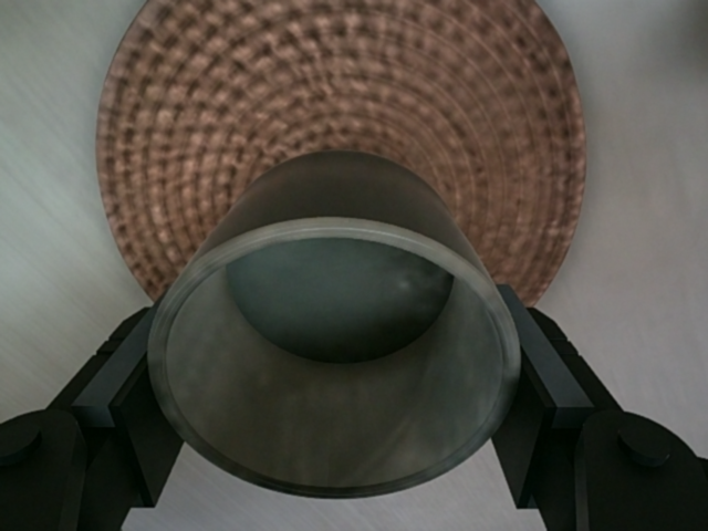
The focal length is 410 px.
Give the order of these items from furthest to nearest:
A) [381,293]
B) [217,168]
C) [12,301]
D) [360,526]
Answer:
1. [360,526]
2. [12,301]
3. [217,168]
4. [381,293]

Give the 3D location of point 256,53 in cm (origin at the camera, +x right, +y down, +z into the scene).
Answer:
(-2.8, -6.0, 11.6)

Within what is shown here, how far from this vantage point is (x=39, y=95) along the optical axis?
0.417ft

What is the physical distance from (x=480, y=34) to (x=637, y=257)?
0.330 feet

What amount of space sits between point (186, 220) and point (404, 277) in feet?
0.269

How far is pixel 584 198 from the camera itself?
0.466 feet

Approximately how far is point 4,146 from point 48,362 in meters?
0.092

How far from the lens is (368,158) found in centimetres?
8.0

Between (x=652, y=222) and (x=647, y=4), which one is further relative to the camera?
(x=652, y=222)

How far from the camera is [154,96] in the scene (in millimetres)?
121

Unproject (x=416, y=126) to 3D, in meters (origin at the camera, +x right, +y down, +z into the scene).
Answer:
(0.019, -0.042, 0.124)

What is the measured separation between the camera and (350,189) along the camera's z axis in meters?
0.060

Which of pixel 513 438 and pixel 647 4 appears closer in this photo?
pixel 513 438

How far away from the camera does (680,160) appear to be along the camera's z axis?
0.136 metres

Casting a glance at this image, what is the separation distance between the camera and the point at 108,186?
133mm

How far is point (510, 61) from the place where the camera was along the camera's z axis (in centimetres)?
11.6

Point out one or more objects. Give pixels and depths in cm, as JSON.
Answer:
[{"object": "cup", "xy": [352, 385], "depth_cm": 10.1}]
